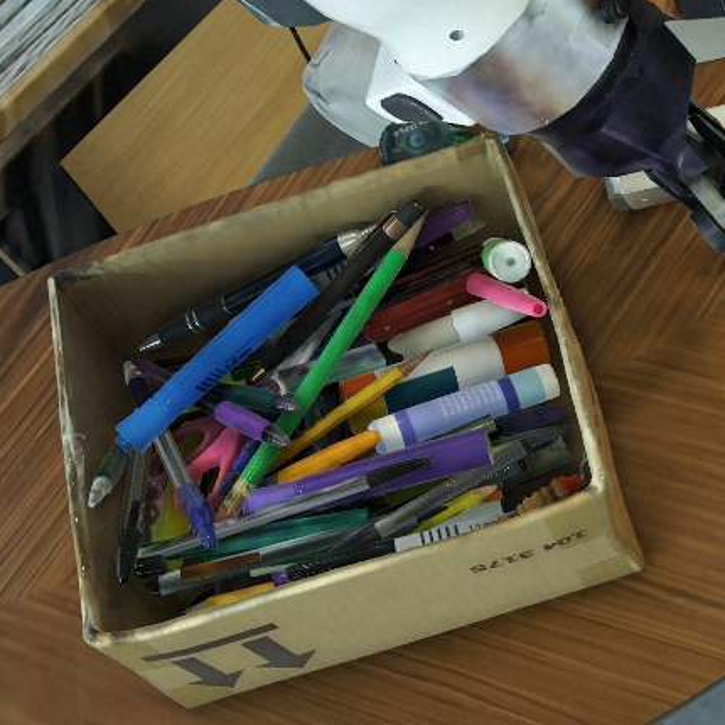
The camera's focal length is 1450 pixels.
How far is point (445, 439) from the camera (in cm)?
67.2
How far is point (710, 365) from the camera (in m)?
0.737
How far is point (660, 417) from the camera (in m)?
0.729
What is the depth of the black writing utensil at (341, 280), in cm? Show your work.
Physical size: about 12.4 cm
Edges: (251, 379), (416, 200)
Apparent size = sqrt((416 - 251)^2 + (379 - 200)^2) = 243 px
Depth = focal length * physical size / apparent size = 1450 * 12.4 / 243 = 74.0 cm
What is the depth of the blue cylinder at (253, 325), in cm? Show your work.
Physical size: about 9.2 cm
Edges: (164, 407), (306, 278)
Apparent size = sqrt((306 - 164)^2 + (407 - 278)^2) = 192 px
Depth = focal length * physical size / apparent size = 1450 * 9.2 / 192 = 69.5 cm
